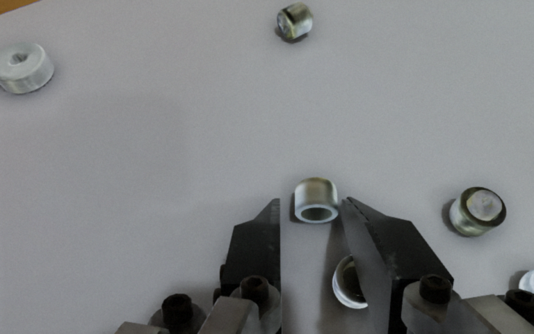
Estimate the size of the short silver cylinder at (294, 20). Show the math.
Physical size ~ 1.7 cm
Endpoints: (279, 28), (310, 12)
Size in the image = sqrt((310 - 279)**2 + (28 - 12)**2) = 35 px
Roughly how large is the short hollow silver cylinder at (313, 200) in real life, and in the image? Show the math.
Physical size ~ 1.4 cm
Endpoints: (294, 200), (337, 200)
Size in the image = 337 - 294 = 43 px
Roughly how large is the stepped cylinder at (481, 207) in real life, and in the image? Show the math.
Physical size ~ 1.0 cm
Endpoints: (474, 215), (495, 194)
Size in the image = sqrt((495 - 474)**2 + (215 - 194)**2) = 30 px
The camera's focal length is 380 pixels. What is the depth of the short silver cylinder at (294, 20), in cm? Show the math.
Depth = focal length * physical size / size in the image = 380 * 1.7 / 35 = 18.5 cm
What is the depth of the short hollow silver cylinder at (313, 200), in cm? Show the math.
Depth = focal length * physical size / size in the image = 380 * 1.4 / 43 = 12.4 cm
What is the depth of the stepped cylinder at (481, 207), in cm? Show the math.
Depth = focal length * physical size / size in the image = 380 * 1.0 / 30 = 12.7 cm
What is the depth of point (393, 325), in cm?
7.9
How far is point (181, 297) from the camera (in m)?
0.065
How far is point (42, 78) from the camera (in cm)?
17.3
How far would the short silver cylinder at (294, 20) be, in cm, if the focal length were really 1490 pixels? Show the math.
Depth = focal length * physical size / size in the image = 1490 * 1.7 / 35 = 72.4 cm
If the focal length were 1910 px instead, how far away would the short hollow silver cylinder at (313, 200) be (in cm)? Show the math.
Depth = focal length * physical size / size in the image = 1910 * 1.4 / 43 = 62.2 cm
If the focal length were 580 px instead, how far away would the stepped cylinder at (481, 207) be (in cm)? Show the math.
Depth = focal length * physical size / size in the image = 580 * 1.0 / 30 = 19.3 cm
